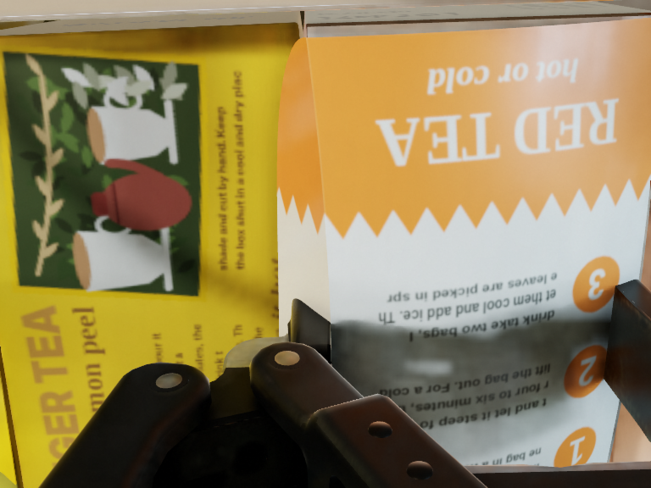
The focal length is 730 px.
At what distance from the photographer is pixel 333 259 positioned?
132mm

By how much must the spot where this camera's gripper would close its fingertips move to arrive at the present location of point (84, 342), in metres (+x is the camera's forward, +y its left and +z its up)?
(0.006, 0.087, -0.011)

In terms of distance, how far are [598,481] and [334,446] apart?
1.33 inches

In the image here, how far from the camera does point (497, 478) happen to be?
93mm

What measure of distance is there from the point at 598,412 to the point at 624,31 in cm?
8.0

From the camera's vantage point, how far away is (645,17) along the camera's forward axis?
13.4 centimetres

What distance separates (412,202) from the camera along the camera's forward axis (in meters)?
0.129

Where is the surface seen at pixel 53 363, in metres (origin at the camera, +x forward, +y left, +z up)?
(0.177, 0.066, -0.029)

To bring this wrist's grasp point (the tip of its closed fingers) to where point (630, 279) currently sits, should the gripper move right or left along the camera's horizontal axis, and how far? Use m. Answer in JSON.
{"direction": "right", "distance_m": 0.034}

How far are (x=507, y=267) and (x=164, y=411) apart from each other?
0.069 metres

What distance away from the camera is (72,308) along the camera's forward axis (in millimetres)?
173

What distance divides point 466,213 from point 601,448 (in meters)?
0.072

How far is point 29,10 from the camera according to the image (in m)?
0.103

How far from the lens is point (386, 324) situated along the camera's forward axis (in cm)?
13.7

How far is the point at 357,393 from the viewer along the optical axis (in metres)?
0.107

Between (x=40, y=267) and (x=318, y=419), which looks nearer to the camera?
(x=318, y=419)

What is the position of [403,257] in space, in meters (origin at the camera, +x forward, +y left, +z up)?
(0.132, -0.014, -0.002)

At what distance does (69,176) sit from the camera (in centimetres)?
16.3

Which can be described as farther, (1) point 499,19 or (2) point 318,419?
(1) point 499,19

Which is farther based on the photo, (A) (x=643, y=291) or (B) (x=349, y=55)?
(A) (x=643, y=291)

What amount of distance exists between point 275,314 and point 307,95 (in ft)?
0.223

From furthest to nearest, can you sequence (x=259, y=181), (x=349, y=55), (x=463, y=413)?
(x=259, y=181), (x=463, y=413), (x=349, y=55)

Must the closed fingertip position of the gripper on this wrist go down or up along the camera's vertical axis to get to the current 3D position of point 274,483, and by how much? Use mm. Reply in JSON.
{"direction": "down", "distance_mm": 26}

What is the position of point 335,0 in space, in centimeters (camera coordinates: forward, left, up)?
(10.3, -0.1, 3.4)

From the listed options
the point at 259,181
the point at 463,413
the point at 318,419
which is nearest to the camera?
the point at 318,419

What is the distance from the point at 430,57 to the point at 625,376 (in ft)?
0.247

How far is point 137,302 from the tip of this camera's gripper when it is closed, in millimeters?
74
